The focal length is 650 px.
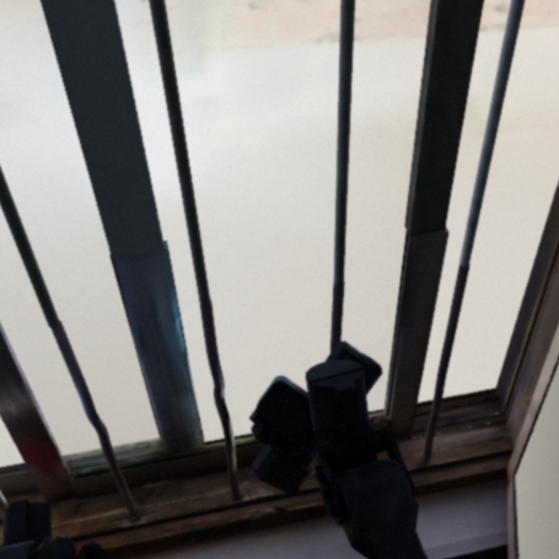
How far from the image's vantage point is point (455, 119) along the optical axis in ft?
2.471

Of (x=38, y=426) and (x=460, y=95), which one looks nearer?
(x=460, y=95)

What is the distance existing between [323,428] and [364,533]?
11.2 cm

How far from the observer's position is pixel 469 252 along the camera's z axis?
2.564ft

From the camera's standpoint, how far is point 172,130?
62.1cm

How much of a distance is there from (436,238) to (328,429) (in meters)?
0.350

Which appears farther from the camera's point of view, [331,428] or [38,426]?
[38,426]

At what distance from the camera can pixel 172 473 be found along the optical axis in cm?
107.9

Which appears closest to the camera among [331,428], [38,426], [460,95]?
[331,428]

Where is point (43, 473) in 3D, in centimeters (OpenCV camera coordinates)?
(-36.5, 30.3, 101.9)

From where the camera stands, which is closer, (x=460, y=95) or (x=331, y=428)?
(x=331, y=428)

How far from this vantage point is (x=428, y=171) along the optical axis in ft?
2.596

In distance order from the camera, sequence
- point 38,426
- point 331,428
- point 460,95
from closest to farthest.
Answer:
1. point 331,428
2. point 460,95
3. point 38,426

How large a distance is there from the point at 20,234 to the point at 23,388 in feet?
1.070

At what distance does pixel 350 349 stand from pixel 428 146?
10.13 inches

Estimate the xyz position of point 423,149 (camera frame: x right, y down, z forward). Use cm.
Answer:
(17.1, -15.3, 77.0)

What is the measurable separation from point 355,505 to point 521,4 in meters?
0.477

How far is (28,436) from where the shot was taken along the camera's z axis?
3.154ft

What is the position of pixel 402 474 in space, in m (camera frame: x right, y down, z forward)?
(0.112, 0.178, 0.574)

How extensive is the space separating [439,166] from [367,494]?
1.365ft

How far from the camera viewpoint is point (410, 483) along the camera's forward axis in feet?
1.904

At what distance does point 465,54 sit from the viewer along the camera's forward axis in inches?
27.77

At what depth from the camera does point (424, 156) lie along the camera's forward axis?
2.549ft
